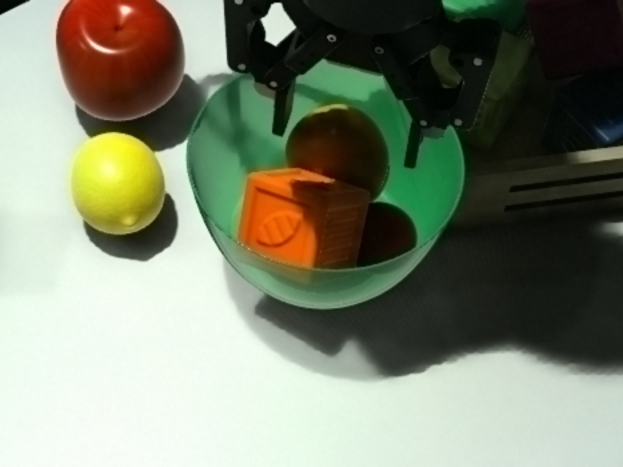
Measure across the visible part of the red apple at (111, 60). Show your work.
True size ≈ 7.3 cm
Opposite edges: (59, 60), (185, 60)
Size in pixels = 185 - 59 = 126 px
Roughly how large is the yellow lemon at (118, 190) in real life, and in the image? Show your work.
True size ≈ 5.8 cm
Opposite edges: (118, 132), (118, 234)
Size in pixels = 234 - 132 = 102 px
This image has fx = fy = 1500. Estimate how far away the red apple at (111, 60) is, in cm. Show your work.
Depth = focal length * true size / size in pixels = 1500 * 7.3 / 126 = 86.9 cm
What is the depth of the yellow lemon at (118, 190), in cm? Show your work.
Depth = focal length * true size / size in pixels = 1500 * 5.8 / 102 = 85.3 cm
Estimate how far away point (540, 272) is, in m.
0.892
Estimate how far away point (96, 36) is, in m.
0.862
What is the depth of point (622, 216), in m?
0.923
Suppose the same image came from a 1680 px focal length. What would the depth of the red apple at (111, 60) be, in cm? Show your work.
Depth = focal length * true size / size in pixels = 1680 * 7.3 / 126 = 97.3 cm
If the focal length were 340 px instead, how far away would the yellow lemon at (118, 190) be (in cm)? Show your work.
Depth = focal length * true size / size in pixels = 340 * 5.8 / 102 = 19.3 cm
